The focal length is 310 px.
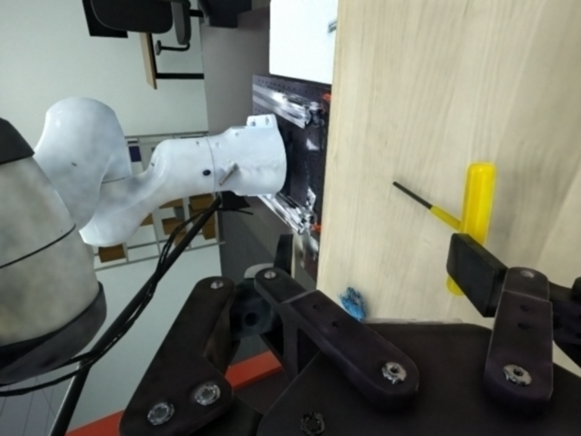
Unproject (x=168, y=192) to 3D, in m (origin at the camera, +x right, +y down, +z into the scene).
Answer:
(-0.219, -0.045, 0.562)

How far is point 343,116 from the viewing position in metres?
0.332

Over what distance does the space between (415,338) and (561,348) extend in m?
0.067

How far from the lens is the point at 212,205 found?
1.114m

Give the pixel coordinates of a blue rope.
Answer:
(349, 303)

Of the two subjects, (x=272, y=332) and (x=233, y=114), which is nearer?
(x=272, y=332)

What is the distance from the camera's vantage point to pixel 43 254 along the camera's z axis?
9.17 inches

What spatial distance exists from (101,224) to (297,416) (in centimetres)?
56.0

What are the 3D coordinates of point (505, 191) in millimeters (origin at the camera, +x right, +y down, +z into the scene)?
(137, -17, 199)

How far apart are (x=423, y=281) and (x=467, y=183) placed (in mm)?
131

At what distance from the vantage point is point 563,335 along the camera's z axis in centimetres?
10.5

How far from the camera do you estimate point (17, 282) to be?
8.69 inches

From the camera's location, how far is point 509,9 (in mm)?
179

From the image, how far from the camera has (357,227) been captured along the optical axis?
0.344 m

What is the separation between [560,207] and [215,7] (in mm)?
978

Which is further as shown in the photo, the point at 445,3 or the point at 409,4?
the point at 409,4

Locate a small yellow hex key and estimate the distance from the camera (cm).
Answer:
(480,175), 16.0 cm

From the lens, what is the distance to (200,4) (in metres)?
0.810
